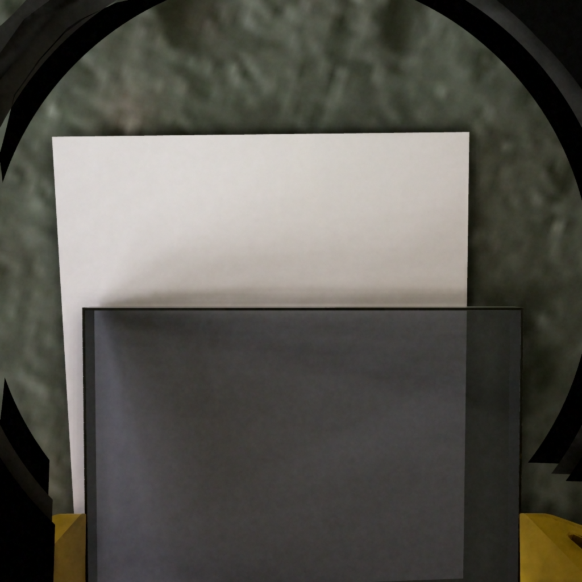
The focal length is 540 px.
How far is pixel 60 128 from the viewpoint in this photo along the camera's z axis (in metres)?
0.104

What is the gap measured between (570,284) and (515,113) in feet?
0.120

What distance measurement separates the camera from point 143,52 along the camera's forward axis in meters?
0.103

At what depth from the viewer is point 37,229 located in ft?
0.347

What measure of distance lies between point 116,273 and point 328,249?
4.1cm

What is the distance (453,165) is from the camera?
0.341ft

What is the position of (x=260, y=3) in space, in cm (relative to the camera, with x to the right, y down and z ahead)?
(-0.6, -5.5, 10.3)

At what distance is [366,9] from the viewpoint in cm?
10.4

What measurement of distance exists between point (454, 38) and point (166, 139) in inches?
2.34

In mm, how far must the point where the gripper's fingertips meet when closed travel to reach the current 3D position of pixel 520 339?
55

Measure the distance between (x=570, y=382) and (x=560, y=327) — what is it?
1.2 cm

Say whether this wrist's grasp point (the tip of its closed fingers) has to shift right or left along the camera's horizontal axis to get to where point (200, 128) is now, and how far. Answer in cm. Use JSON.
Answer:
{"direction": "left", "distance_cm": 2.0}

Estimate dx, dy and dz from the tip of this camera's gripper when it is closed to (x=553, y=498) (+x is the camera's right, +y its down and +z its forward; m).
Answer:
(0.054, -0.002, 0.012)

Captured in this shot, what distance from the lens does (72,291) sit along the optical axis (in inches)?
4.08

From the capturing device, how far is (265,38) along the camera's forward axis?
0.104m

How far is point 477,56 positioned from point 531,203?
0.031 m

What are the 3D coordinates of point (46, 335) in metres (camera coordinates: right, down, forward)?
(-0.049, 0.009, 0.108)

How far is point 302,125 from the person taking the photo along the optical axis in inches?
4.15

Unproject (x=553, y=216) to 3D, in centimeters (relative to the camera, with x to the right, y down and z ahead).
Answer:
(5.3, -1.5, 10.9)

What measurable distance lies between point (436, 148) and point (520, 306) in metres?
0.037

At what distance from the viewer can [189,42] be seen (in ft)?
0.339
